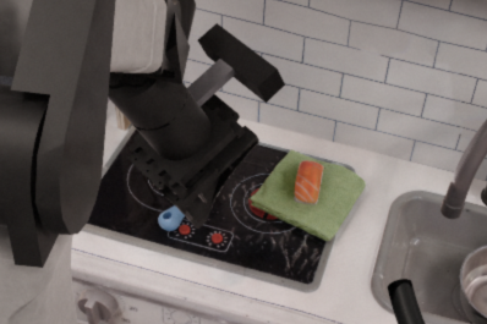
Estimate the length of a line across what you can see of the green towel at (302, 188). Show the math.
True span ≈ 10.6 cm
Edges: (271, 173), (349, 212)
Span in the image = sqrt((349 - 271)^2 + (212 - 173)^2) = 87 px
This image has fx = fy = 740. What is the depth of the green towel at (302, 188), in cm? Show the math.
Depth = focal length * true span / span in the image = 740 * 10.6 / 87 = 90.2 cm
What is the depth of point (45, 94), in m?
0.313
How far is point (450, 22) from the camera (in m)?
0.785
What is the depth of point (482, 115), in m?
0.860
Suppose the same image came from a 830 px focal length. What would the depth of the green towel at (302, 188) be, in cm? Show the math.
Depth = focal length * true span / span in the image = 830 * 10.6 / 87 = 101.1 cm
